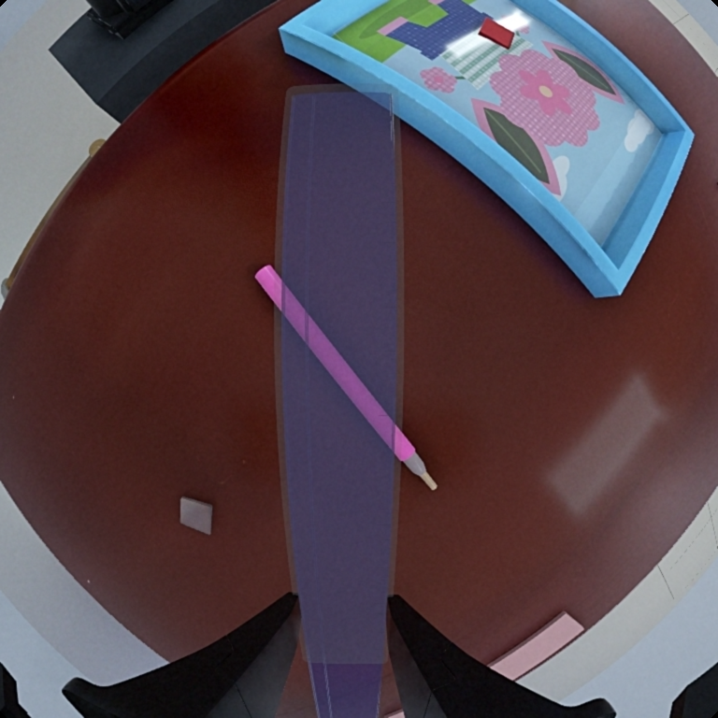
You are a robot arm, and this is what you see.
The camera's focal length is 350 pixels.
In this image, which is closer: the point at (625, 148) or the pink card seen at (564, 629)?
The point at (625, 148)
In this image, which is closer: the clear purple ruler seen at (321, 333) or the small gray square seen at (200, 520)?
The clear purple ruler
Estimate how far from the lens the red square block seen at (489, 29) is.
109 millimetres
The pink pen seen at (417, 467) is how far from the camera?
128 millimetres
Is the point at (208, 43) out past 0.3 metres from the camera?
No
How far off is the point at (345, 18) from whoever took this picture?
106 millimetres
